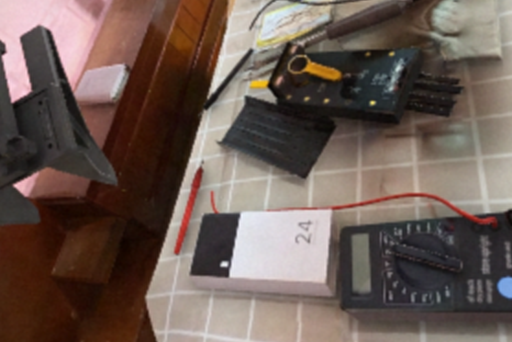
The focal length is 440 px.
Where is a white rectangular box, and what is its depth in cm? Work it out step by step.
Location: (283, 260)
Edges: (261, 292), (267, 211)
Span in pixels = sqrt((267 - 261)^2 + (292 - 211)^2) = 81 px
True span: about 6.8 cm
Distance = focal length * true span / span in pixels = 440 * 6.8 / 81 = 36.9 cm
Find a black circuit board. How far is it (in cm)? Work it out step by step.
Location: (382, 72)
Edges: (269, 80), (462, 88)
Span in pixels = sqrt((462 - 269)^2 + (88 - 80)^2) = 193 px
True span: about 17.8 cm
Distance = focal length * true span / span in pixels = 440 * 17.8 / 193 = 40.6 cm
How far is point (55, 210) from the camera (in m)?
0.683
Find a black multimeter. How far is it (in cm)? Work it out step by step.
Location: (468, 274)
Edges: (445, 217), (445, 321)
Span in pixels = 321 - 217 = 104 px
True span: about 6.9 cm
Distance = focal length * true span / span in pixels = 440 * 6.9 / 104 = 29.2 cm
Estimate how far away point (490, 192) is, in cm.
32.7
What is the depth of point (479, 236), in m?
0.295
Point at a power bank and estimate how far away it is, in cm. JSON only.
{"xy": [103, 83], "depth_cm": 67.5}
